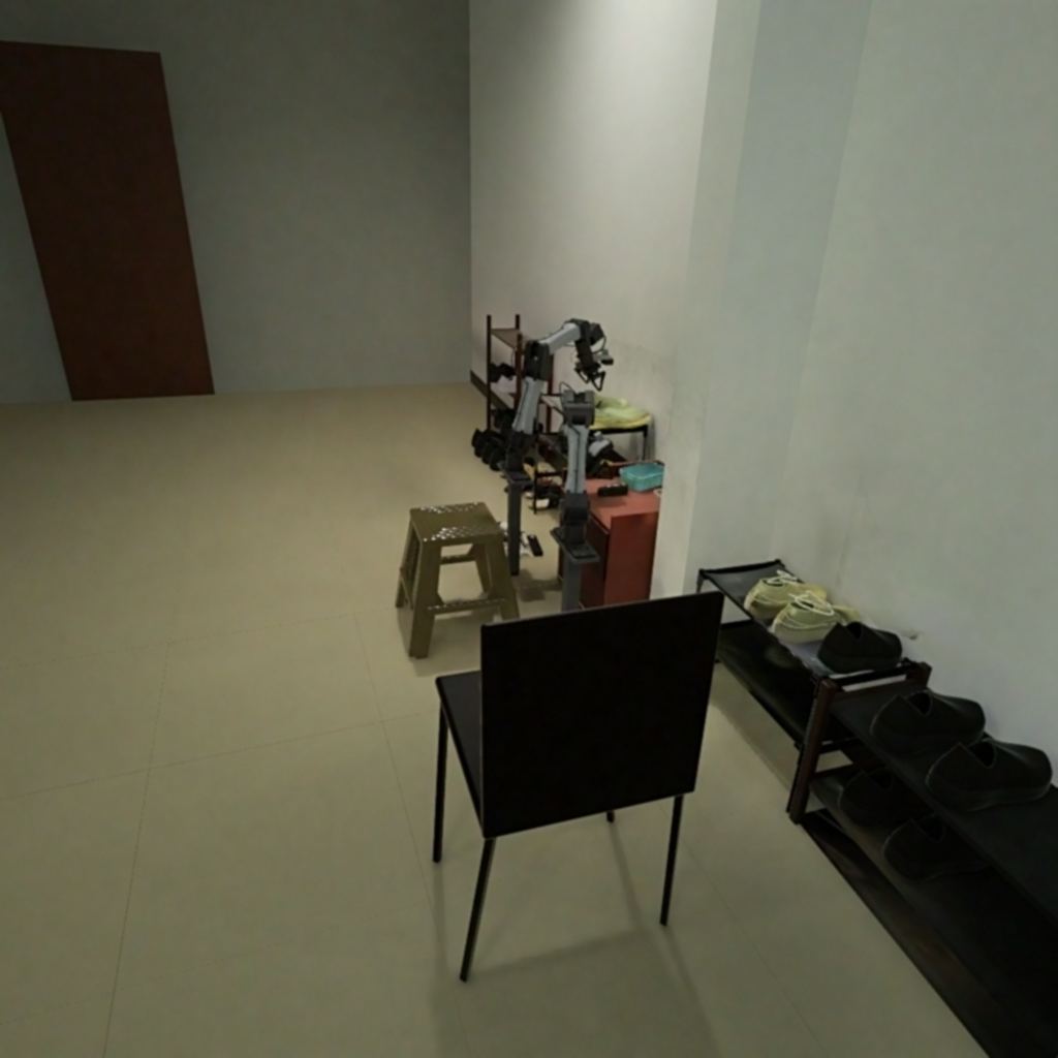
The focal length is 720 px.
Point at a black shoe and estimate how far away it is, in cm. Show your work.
Pixel: (962, 786)
Edges: (927, 783), (1050, 761)
Size in the image = √((1050 − 927)² + (783 − 761)²) = 125 px
Real size ≈ 24.4 cm
Distance from the camera = focal length × real size ÷ size in the image = 720 × 24.4 ÷ 125 = 140.5 cm
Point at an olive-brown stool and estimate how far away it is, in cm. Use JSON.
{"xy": [453, 521], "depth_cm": 234.6}
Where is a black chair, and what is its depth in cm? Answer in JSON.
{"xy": [512, 725], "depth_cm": 106.3}
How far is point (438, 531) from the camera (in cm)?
227.3
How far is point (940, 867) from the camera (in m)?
1.446
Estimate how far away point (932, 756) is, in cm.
144.0
